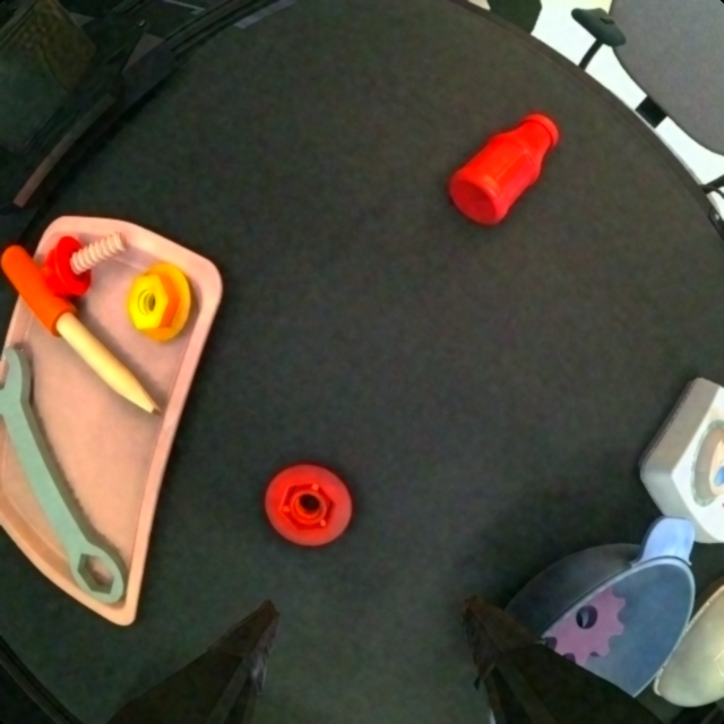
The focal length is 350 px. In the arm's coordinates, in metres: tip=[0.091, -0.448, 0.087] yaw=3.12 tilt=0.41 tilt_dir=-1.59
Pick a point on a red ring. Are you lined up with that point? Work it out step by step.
Red ring: at (293, 518)
Spot straight below the gripper: (368, 545)
Offset right in the image ≈ -0.032 m
Offset up in the image ≈ 0.017 m
Image right, in the arm's axes = (cos(yaw), sin(yaw)) = (cos(3.12), sin(3.12)) = (-1.000, 0.022)
Image up, in the arm's axes = (-sin(yaw), cos(yaw)) = (-0.022, -1.000)
Move = offset right × image right + offset up × image up = -0.032 × (-1.000, 0.022) + 0.017 × (-0.022, -1.000) = (0.032, -0.018) m
New position = tip + move = (0.091, -0.448) + (0.032, -0.018) = (0.123, -0.466) m
Length of the move = √(0.032² + (-0.018)²) = 0.037 m
Lined up (within 0.02 m)? 0.037 ≥ 0.02, so no
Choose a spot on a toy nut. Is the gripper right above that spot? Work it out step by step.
Toy nut: at (172, 315)
Spot straight below the gripper: (368, 545)
Offset right in the image ≈ -0.088 m
Offset up in the image ≈ 0.106 m
Image right, in the arm's axes = (cos(yaw), sin(yaw)) = (cos(3.12), sin(3.12)) = (-1.000, 0.022)
Image up, in the arm's axes = (-sin(yaw), cos(yaw)) = (-0.022, -1.000)
Move = offset right × image right + offset up × image up = -0.088 × (-1.000, 0.022) + 0.106 × (-0.022, -1.000) = (0.086, -0.108) m
New position = tip + move = (0.091, -0.448) + (0.086, -0.108) = (0.177, -0.556) m
Length of the move = √(0.086² + (-0.108)²) = 0.138 m
Lined up (within 0.02 m)? 0.138 ≥ 0.02, so no
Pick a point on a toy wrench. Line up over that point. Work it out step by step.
Toy wrench: at (39, 459)
Spot straight below the gripper: (368, 545)
Offset right in the image ≈ -0.184 m
Offset up in the image ≈ 0.029 m
Image right, in the arm's axes = (cos(yaw), sin(yaw)) = (cos(3.12), sin(3.12)) = (-1.000, 0.022)
Image up, in the arm's axes = (-sin(yaw), cos(yaw)) = (-0.022, -1.000)
Move = offset right × image right + offset up × image up = -0.184 × (-1.000, 0.022) + 0.029 × (-0.022, -1.000) = (0.183, -0.033) m
New position = tip + move = (0.091, -0.448) + (0.183, -0.033) = (0.274, -0.481) m
Length of the move = √(0.183² + (-0.033)²) = 0.186 m
Lined up before the move (within 0.02 m)? 0.186 ≥ 0.02, so no
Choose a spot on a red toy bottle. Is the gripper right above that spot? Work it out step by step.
Red toy bottle: at (491, 201)
Spot straight below the gripper: (368, 545)
Offset right in the image ≈ 0.053 m
Offset up in the image ≈ 0.153 m
Image right, in the arm's axes = (cos(yaw), sin(yaw)) = (cos(3.12), sin(3.12)) = (-1.000, 0.022)
Image up, in the arm's axes = (-sin(yaw), cos(yaw)) = (-0.022, -1.000)
Move = offset right × image right + offset up × image up = 0.053 × (-1.000, 0.022) + 0.153 × (-0.022, -1.000) = (-0.056, -0.152) m
New position = tip + move = (0.091, -0.448) + (-0.056, -0.152) = (0.035, -0.600) m
Length of the move = √((-0.056)² + (-0.152)²) = 0.162 m
Lined up (within 0.02 m)? 0.162 ≥ 0.02, so no
